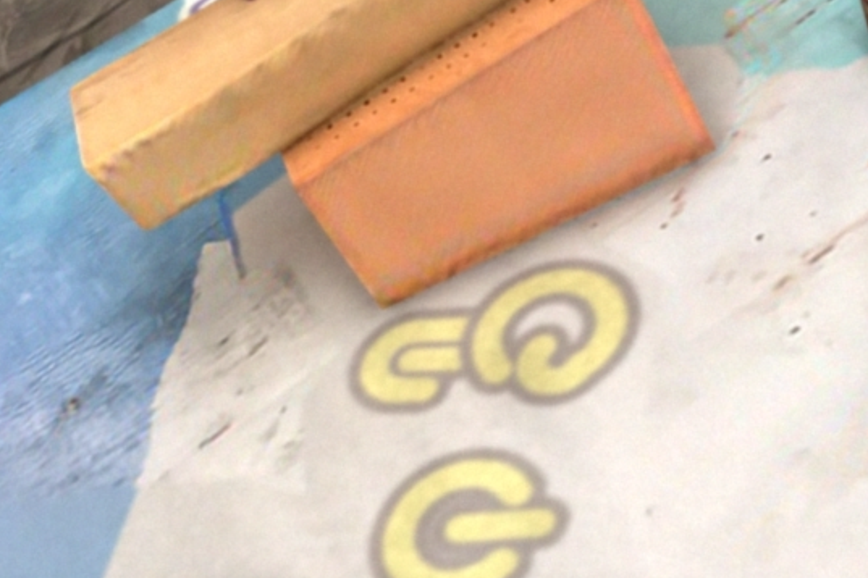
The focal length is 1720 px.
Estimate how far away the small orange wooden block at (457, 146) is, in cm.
47.1
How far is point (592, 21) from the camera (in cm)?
45.9
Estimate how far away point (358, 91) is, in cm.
47.6
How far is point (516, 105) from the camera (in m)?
0.467
